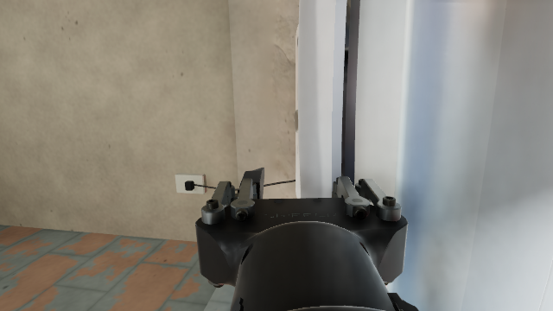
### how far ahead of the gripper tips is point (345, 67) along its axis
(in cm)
about 33 cm

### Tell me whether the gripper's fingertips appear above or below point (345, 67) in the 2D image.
below

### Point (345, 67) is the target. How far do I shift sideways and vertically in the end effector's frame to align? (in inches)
right: 5 in and up: 4 in

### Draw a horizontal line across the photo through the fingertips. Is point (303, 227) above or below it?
below

